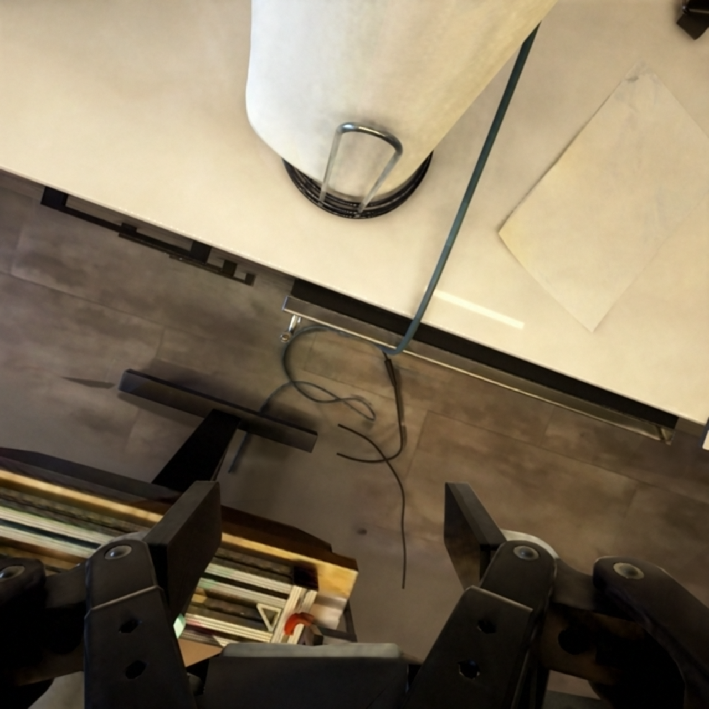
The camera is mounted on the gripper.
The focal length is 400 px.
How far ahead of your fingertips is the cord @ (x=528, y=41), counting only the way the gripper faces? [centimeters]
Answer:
23.4 centimeters
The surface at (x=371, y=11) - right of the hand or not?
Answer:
yes
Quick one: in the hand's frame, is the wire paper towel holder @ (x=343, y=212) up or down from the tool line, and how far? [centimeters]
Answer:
17.1 centimeters up
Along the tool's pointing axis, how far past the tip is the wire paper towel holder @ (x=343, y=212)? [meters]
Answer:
0.304 meters
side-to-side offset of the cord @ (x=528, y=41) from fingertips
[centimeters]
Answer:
15.7 centimeters right
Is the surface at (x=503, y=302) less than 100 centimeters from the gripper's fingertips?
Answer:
yes
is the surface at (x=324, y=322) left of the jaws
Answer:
yes
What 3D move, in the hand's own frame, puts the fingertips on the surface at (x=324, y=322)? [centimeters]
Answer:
3.2 centimeters left; 5.2 centimeters up; 37.4 centimeters forward
